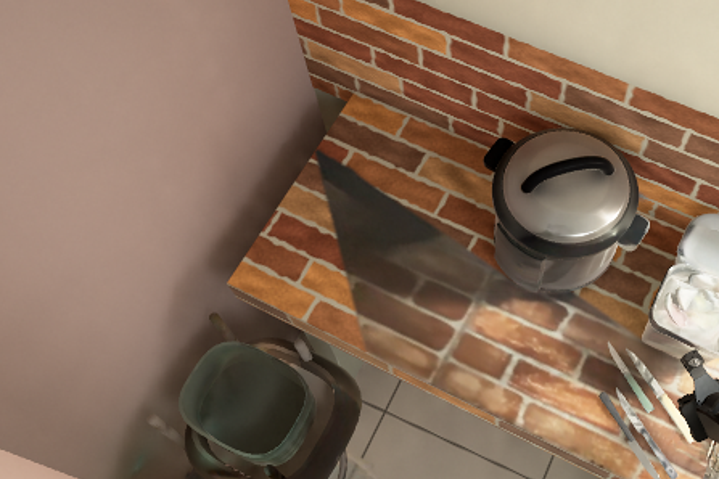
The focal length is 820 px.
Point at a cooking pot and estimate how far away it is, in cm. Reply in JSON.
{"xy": [594, 198], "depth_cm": 140.6}
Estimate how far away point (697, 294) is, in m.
1.464
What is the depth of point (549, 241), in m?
1.407
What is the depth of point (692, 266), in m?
1.477
